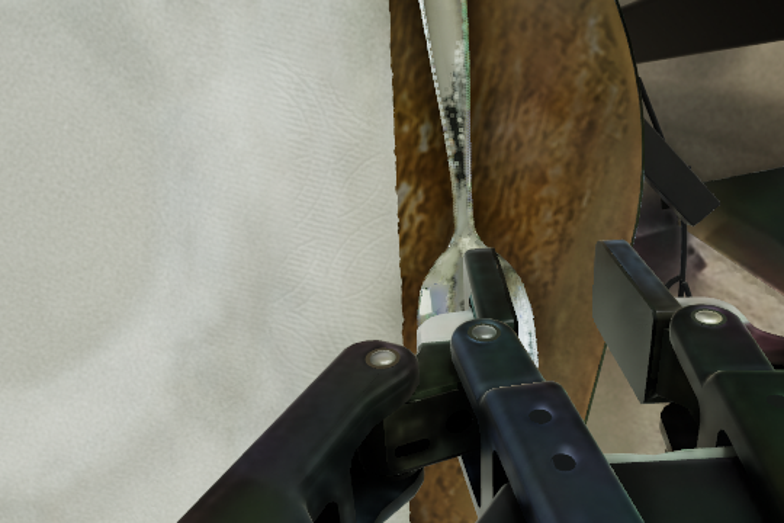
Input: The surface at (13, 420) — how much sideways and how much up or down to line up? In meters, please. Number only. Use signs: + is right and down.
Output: [-0.166, 0.074]
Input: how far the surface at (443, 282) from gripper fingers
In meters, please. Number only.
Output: 0.069
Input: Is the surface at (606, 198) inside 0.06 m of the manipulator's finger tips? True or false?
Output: False.
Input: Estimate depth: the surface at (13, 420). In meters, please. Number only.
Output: 0.238
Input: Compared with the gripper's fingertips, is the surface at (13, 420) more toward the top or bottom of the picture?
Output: Bottom.
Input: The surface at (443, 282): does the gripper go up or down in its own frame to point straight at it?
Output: down
